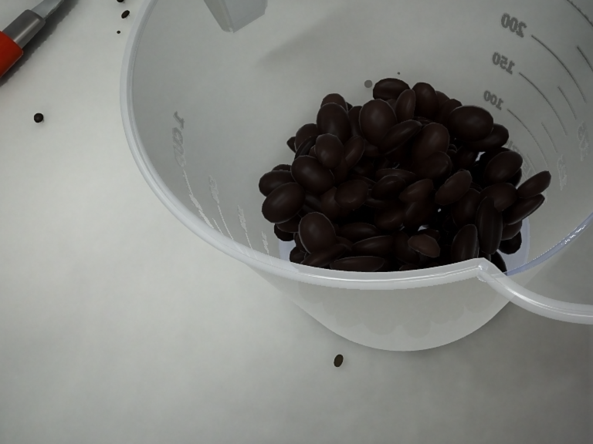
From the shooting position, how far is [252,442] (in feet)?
0.464

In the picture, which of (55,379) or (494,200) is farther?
(55,379)

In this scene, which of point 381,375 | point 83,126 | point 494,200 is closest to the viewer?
point 494,200

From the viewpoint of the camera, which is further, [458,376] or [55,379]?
[55,379]

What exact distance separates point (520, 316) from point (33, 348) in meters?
0.140

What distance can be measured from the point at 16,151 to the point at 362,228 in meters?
0.142

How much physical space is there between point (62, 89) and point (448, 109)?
15.0 cm

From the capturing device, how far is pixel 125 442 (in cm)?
14.8

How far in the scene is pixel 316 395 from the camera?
14.3 centimetres

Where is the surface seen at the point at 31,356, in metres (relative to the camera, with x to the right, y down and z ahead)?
(-0.080, 0.041, 0.165)

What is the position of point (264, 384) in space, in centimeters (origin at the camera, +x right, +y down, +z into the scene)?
(-0.9, 4.4, 14.7)

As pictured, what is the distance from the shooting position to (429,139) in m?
0.127

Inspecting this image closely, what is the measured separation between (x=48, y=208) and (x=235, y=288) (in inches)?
2.98

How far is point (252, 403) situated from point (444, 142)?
0.083 metres

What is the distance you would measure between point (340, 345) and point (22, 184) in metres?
0.127

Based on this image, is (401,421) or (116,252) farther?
(116,252)

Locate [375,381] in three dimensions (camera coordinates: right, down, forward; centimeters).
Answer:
(2.0, 4.1, 14.2)

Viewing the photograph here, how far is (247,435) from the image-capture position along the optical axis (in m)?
0.142

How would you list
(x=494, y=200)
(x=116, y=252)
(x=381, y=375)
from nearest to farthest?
(x=494, y=200)
(x=381, y=375)
(x=116, y=252)

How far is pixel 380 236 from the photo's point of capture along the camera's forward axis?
123mm

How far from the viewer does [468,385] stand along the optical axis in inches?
5.38

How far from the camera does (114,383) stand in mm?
156

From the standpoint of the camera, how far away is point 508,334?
140 millimetres
